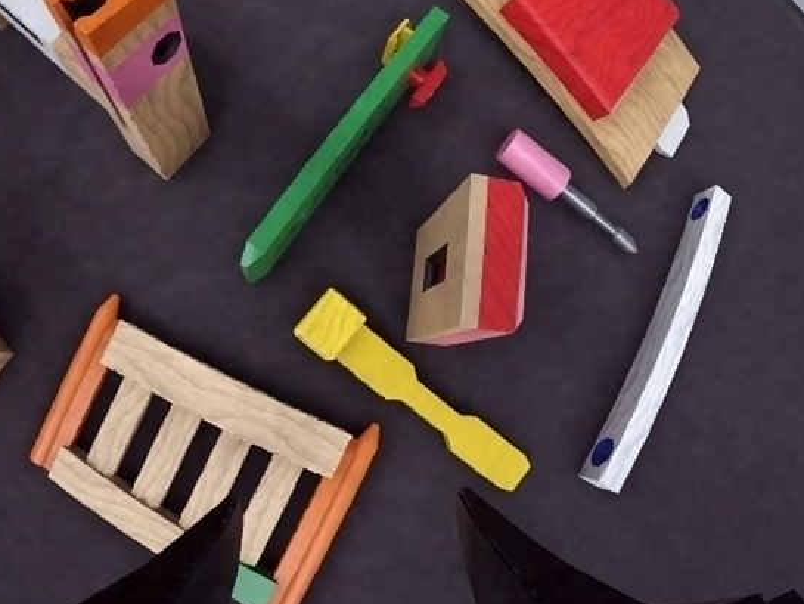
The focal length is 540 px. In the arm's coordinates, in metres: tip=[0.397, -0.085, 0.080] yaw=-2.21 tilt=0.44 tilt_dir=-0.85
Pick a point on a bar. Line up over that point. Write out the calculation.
Bar: at (635, 408)
Going straight down, the gripper lands at: (321, 460)
Gap right in the image ≈ 0.142 m
Gap up in the image ≈ 0.013 m
Image right, in the arm's axes = (cos(yaw), sin(yaw)) = (cos(-2.21), sin(-2.21)) = (-0.597, -0.803)
Image up, in the arm's axes = (-sin(yaw), cos(yaw)) = (0.803, -0.597)
Move = gap right × image right + gap up × image up = 0.142 × (-0.597, -0.803) + 0.013 × (0.803, -0.597) = (-0.074, -0.122) m
New position = tip + move = (0.397, -0.085) + (-0.074, -0.122) = (0.323, -0.207) m
Distance to move = √((-0.074)² + (-0.122)²) = 0.143 m
Lined up before moving (within 0.02 m)? 0.143 ≥ 0.02, so no
